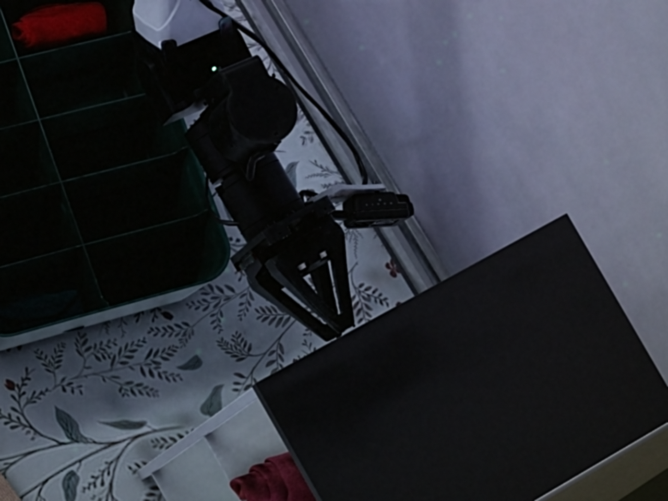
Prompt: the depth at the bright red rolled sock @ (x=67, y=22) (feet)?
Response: 7.7 feet

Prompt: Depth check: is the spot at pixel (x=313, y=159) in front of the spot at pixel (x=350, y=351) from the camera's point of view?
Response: no

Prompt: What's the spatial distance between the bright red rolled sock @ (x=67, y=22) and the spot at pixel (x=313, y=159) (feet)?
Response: 0.8 feet

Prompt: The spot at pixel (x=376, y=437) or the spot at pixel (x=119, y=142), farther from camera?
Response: the spot at pixel (x=119, y=142)

